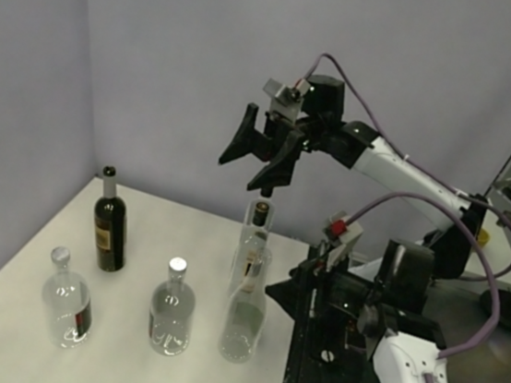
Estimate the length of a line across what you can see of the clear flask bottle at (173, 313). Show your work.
True size ≈ 8.9 cm
Opposite edges: (149, 311), (194, 315)
Size in pixels = √((194 - 149)² + (315 - 311)²) = 45 px
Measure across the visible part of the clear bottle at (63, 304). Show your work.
True size ≈ 8.9 cm
Opposite edges: (42, 306), (90, 302)
Size in pixels = √((90 - 42)² + (306 - 302)²) = 48 px
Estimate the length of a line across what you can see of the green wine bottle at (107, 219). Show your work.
True size ≈ 7.4 cm
Opposite edges: (94, 219), (127, 219)
Size in pixels = 127 - 94 = 33 px
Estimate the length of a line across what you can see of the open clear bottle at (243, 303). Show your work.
True size ≈ 7.4 cm
Opposite edges: (229, 299), (267, 310)
Size in pixels = √((267 - 229)² + (310 - 299)²) = 40 px
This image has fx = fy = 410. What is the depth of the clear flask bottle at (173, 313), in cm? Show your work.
Depth = focal length × true size / size in pixels = 410 × 8.9 / 45 = 81.1 cm
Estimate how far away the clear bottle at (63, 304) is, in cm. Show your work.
Depth = focal length × true size / size in pixels = 410 × 8.9 / 48 = 76.0 cm
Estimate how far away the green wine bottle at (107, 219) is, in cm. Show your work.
Depth = focal length × true size / size in pixels = 410 × 7.4 / 33 = 91.9 cm
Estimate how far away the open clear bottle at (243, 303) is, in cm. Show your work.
Depth = focal length × true size / size in pixels = 410 × 7.4 / 40 = 75.8 cm
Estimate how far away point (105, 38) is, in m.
1.08
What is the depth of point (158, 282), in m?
1.02
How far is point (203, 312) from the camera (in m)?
0.97
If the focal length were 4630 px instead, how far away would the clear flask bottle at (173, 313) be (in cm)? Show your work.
Depth = focal length × true size / size in pixels = 4630 × 8.9 / 45 = 915.7 cm
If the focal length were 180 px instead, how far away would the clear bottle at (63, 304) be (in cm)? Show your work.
Depth = focal length × true size / size in pixels = 180 × 8.9 / 48 = 33.4 cm
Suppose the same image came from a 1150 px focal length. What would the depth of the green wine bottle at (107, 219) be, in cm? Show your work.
Depth = focal length × true size / size in pixels = 1150 × 7.4 / 33 = 257.9 cm
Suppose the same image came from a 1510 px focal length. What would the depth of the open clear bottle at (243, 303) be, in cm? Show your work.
Depth = focal length × true size / size in pixels = 1510 × 7.4 / 40 = 279.4 cm
